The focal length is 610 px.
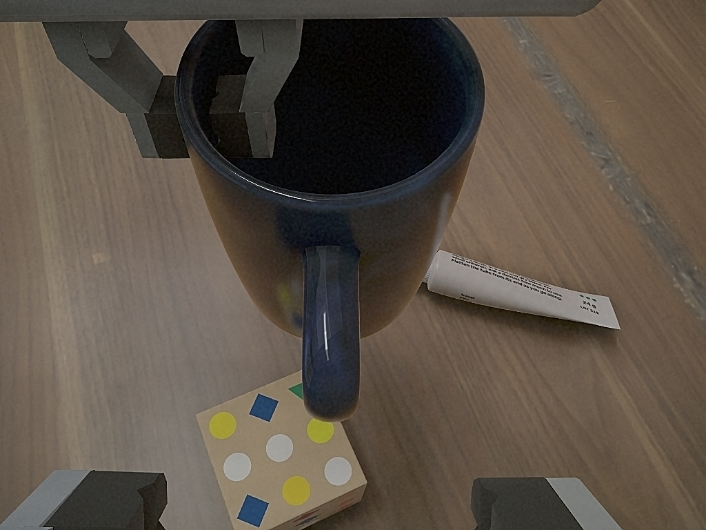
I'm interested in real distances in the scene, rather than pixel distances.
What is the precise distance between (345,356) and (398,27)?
102 millimetres

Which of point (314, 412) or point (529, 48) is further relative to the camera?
point (529, 48)

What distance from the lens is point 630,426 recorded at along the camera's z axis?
324mm

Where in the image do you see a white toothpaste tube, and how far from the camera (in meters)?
[476,275], 0.336 meters

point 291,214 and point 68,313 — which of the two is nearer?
point 291,214

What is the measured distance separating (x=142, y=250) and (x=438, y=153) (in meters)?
0.23

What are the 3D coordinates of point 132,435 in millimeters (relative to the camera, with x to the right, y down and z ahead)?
(-113, 87, 312)

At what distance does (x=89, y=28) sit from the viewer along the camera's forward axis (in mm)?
141

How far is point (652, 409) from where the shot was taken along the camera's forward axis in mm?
329

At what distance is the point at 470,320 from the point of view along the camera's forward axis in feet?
1.15

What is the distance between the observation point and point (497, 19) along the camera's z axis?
469 mm

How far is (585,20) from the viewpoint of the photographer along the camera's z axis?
47.2 centimetres

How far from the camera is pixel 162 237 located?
368mm

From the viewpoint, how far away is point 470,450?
315 mm

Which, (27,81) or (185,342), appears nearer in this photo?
(185,342)

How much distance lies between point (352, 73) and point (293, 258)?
0.08 metres

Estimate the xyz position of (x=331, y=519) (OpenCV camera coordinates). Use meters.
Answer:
(-0.010, 0.124, 0.297)

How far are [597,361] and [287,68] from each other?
265mm
